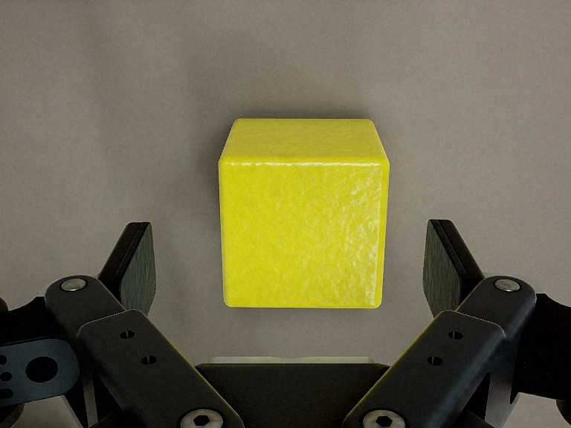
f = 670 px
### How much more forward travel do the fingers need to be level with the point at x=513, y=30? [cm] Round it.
Approximately 5 cm.

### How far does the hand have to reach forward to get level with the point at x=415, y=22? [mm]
Approximately 53 mm.

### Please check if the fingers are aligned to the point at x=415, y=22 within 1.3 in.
No.

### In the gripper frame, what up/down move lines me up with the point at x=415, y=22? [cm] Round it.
Up 5 cm.

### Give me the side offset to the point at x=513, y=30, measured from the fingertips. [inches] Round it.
Right 3 in.

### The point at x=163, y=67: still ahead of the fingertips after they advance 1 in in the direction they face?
Yes.

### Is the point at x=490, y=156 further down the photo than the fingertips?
No.

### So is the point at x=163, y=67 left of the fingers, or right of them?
Left.

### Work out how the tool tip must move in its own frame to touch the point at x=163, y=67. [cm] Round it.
Left 4 cm, up 4 cm, forward 5 cm.

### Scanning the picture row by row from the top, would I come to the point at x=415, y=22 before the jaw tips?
Yes.

